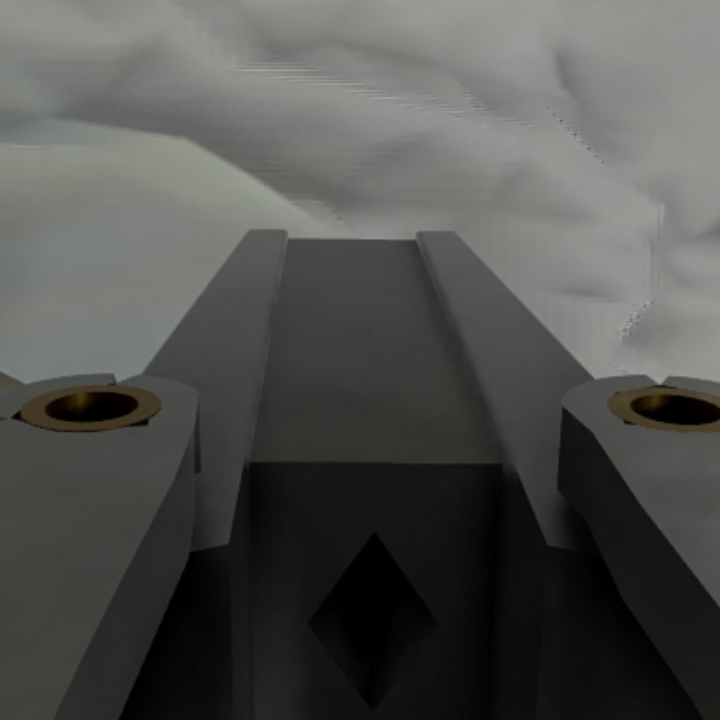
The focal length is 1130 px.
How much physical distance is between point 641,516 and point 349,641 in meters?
0.032

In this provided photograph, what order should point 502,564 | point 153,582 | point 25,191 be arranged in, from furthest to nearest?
point 25,191, point 502,564, point 153,582

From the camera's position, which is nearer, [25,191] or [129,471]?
[129,471]

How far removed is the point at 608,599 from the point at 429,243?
68 millimetres

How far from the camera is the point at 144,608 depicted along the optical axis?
0.122ft

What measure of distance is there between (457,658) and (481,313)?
0.031 m

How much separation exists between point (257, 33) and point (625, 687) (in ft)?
0.506

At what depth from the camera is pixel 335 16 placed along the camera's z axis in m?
0.185

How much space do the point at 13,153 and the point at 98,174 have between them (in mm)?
14

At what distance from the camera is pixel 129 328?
0.665ft

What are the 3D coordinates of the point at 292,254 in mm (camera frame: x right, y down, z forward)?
(-7, -10, 110)

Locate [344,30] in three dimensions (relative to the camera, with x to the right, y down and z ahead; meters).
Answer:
(-0.003, -0.054, 0.186)

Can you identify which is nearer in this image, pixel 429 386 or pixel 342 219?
pixel 429 386

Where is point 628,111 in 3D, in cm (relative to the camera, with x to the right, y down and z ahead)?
(4.6, -4.2, 19.2)

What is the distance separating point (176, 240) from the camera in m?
0.185

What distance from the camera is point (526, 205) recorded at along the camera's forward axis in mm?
190

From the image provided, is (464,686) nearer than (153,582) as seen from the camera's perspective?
No

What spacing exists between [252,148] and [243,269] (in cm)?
9.7

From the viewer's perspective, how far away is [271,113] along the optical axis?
0.603 feet

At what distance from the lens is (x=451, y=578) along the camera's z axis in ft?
0.202

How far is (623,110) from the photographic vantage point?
192 mm

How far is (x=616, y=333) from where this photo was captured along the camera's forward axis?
0.192 m

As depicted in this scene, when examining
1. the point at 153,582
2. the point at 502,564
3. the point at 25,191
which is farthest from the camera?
the point at 25,191
